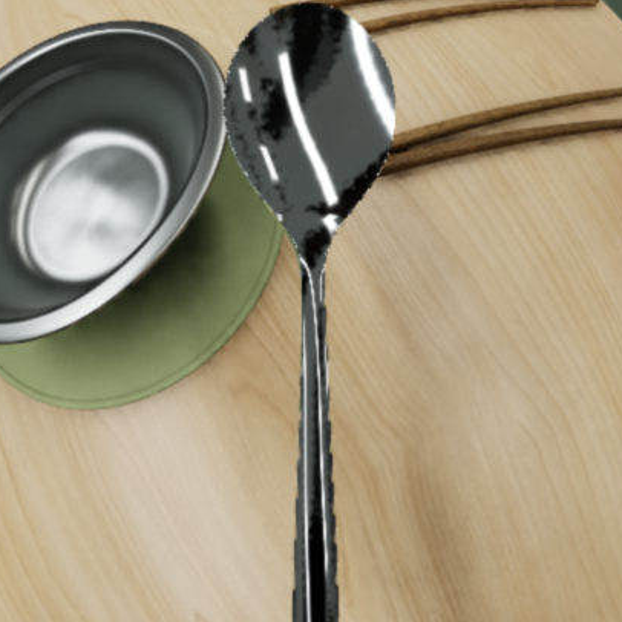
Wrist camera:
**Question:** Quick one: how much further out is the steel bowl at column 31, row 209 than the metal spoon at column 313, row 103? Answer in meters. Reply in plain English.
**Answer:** The steel bowl at column 31, row 209 is more remote from the camera than the metal spoon at column 313, row 103 by 0.084 metres.

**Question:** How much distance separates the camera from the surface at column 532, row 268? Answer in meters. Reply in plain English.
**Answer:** The image puts the surface at column 532, row 268 at a depth of 0.177 metres.

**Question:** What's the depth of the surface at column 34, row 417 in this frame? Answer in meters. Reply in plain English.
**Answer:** The depth at the surface at column 34, row 417 is 0.159 metres.

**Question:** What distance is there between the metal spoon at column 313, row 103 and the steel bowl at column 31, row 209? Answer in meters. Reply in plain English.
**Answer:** The direct distance between the metal spoon at column 313, row 103 and the steel bowl at column 31, row 209 works out to 0.155 metres.

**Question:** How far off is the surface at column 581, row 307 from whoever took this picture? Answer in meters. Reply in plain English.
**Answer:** As far as I can tell, the surface at column 581, row 307 is 0.174 metres from the camera.

